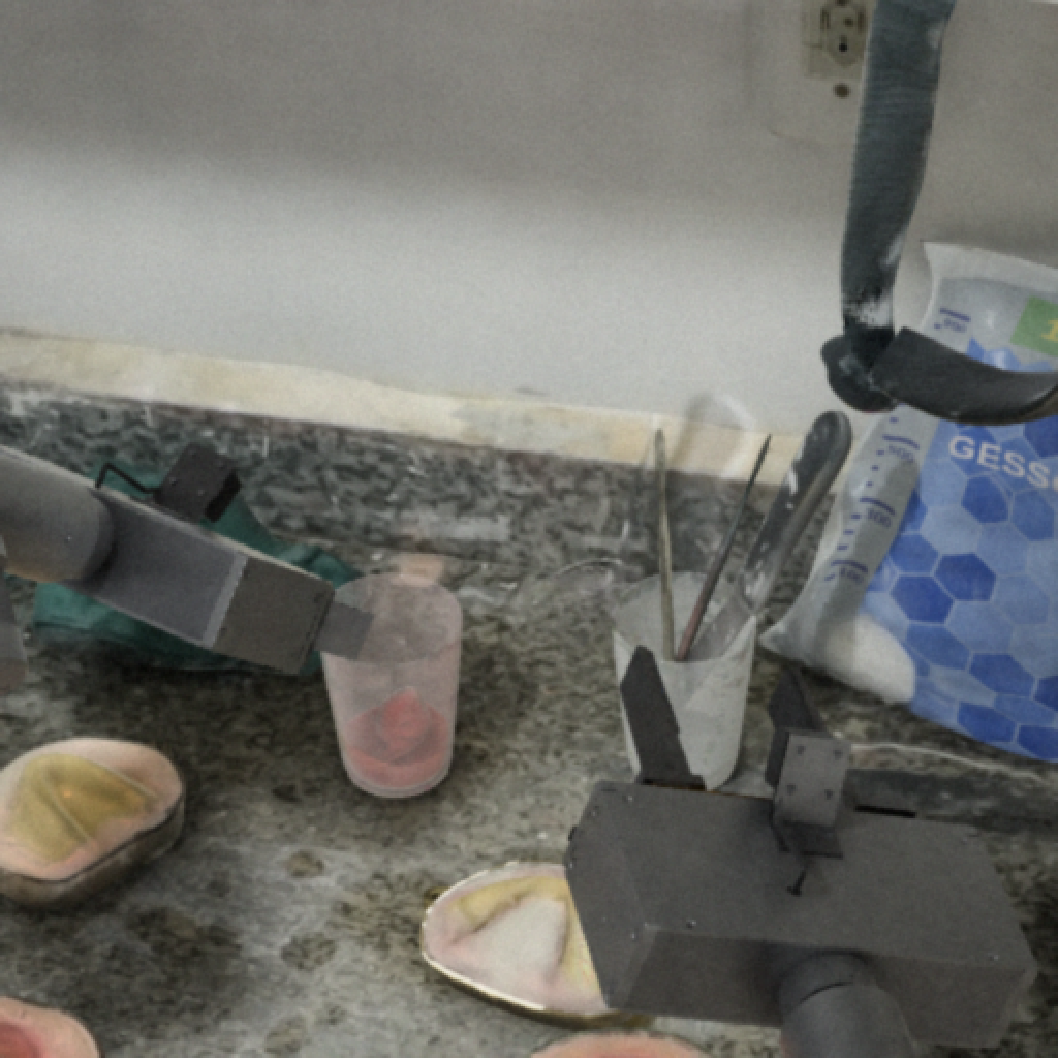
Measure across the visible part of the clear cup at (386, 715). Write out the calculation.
Actual size ≈ 10.9 cm
Edges: (381, 795), (396, 572)
Size in pixels = √((396 - 381)² + (795 - 572)²) = 224 px
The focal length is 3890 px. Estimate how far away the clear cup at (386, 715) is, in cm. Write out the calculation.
Distance = focal length × actual size / size in pixels = 3890 × 10.9 / 224 = 189.3 cm
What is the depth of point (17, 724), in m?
1.943
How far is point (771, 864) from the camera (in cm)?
148.3
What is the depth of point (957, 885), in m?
1.512
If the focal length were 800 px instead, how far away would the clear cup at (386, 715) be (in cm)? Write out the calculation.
Distance = focal length × actual size / size in pixels = 800 × 10.9 / 224 = 38.9 cm
